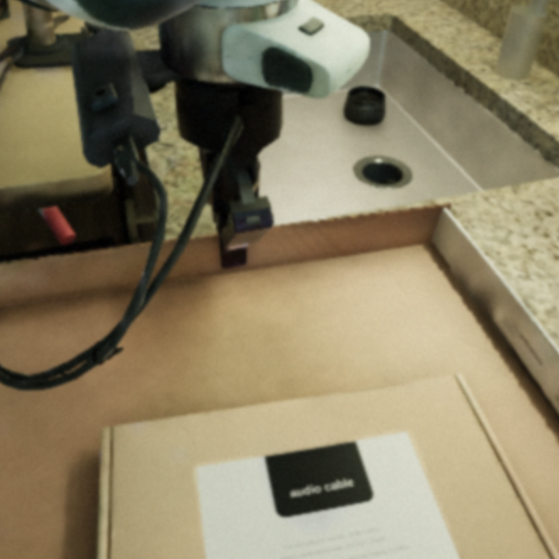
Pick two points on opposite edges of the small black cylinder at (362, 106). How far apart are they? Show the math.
Actual size ~ 6.8 cm
Edges: (343, 106), (384, 106)
Size in the image = 384 - 343 = 41 px
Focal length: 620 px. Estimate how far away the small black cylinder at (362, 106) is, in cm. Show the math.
Distance = focal length * actual size / size in the image = 620 * 6.8 / 41 = 102.8 cm
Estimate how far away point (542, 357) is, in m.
0.42
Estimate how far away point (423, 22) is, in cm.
103.8
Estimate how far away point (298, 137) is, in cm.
99.0
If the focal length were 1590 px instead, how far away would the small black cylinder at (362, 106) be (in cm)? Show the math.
Distance = focal length * actual size / size in the image = 1590 * 6.8 / 41 = 263.7 cm
